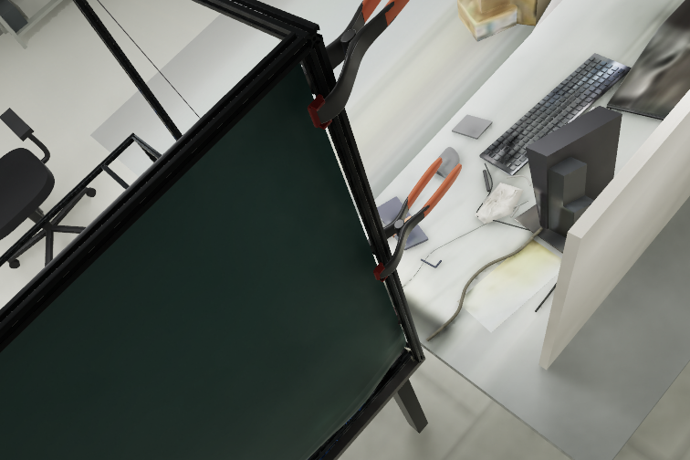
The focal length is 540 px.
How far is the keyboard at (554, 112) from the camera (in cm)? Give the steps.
Actual span ≈ 48.4 cm
Endpoints: (495, 165), (614, 60)
Span in the image = √((614 − 495)² + (165 − 60)²) = 159 px
Depth = focal length × actual span ÷ span in the image = 540 × 48.4 ÷ 159 = 164.4 cm
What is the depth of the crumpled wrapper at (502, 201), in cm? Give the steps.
Actual span ≈ 13.1 cm
Endpoints: (485, 223), (514, 187)
Span in the image = √((514 − 485)² + (223 − 187)²) = 46 px
Depth = focal length × actual span ÷ span in the image = 540 × 13.1 ÷ 46 = 153.8 cm
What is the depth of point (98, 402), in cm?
65.3
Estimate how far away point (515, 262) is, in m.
1.416
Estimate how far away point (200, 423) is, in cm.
84.1
